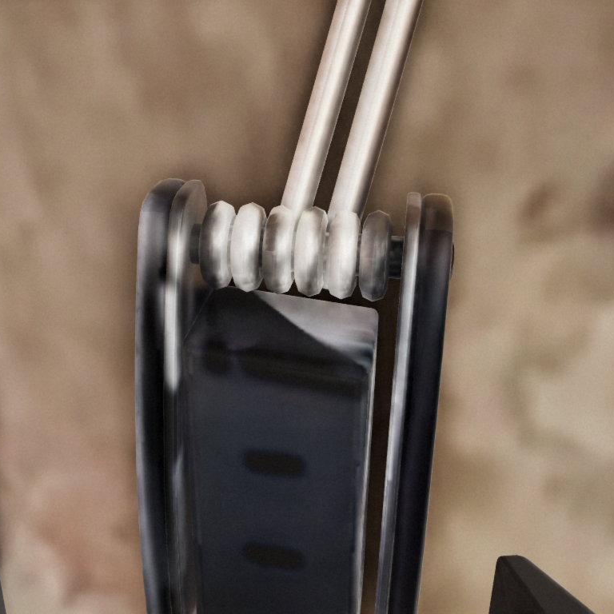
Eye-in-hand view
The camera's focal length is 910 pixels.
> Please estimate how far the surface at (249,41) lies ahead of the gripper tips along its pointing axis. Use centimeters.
Something like 5.0 cm.
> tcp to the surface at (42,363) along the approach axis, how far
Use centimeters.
About 5.3 cm.
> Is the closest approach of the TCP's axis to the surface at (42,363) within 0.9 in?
no
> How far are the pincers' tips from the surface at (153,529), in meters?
Close to 0.025 m.
